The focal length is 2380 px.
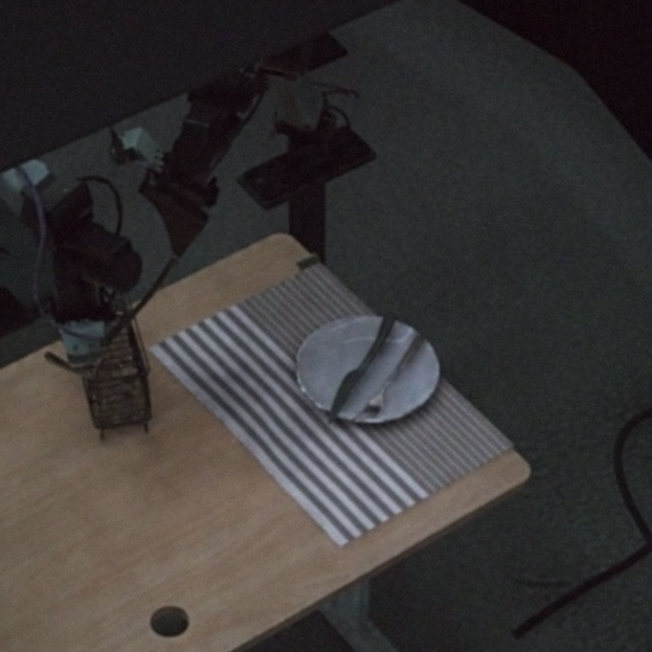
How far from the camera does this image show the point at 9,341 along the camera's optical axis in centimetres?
427.0

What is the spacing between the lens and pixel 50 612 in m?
3.09

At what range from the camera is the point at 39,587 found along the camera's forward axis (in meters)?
3.12

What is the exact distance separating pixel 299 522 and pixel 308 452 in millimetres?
123

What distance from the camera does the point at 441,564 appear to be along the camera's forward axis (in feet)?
12.85

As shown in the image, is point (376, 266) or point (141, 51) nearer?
point (141, 51)

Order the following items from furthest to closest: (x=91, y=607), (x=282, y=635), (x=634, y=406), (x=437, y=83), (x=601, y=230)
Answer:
(x=437, y=83)
(x=601, y=230)
(x=634, y=406)
(x=282, y=635)
(x=91, y=607)

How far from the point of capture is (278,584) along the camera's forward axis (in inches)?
122.92

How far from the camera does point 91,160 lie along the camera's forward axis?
4609 millimetres

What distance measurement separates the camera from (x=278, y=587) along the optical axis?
10.231 ft

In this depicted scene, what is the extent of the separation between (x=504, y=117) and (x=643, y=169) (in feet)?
0.98

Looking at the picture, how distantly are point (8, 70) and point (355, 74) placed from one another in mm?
3490

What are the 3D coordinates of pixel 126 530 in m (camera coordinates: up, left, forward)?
(-0.273, 0.268, 3.185)

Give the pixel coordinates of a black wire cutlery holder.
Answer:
(136, 349)

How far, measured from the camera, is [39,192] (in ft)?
10.04

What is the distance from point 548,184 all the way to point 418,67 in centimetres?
42.6

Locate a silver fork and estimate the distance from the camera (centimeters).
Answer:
[377,403], 332.7 centimeters

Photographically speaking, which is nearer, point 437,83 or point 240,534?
point 240,534

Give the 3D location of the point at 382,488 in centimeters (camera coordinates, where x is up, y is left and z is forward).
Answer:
(-22.1, -7.7, 323.5)
